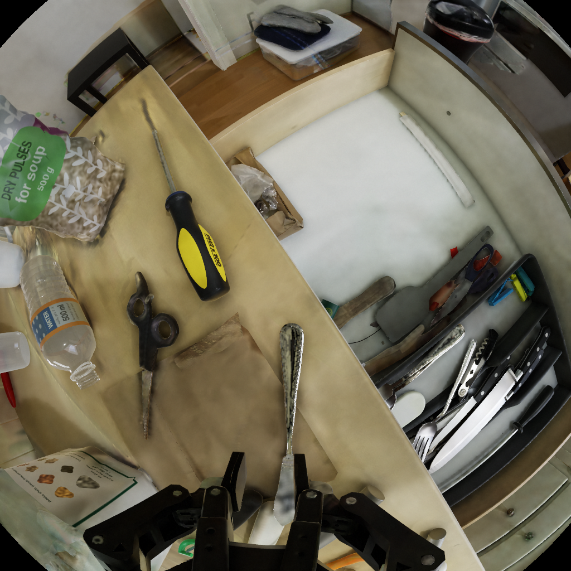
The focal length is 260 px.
Which is closer to where the photo was taken from, the grey spatula at <414, 309> or the spreader at <288, 339>?

The spreader

Distance of pixel <199, 434> from the lens?

About 199 millimetres

What is the direct line distance between the clear plastic bottle at <73, 338> and the grey spatula at <414, 309>?

About 427 millimetres

Give the depth of the scissors at <148, 350> relative to the camera.

About 203 millimetres

At what distance from the camera does the clear plastic bottle at <73, 338> appear?

About 182 millimetres

Tell me the distance from the viewpoint to pixel <337, 435>.

About 181 millimetres

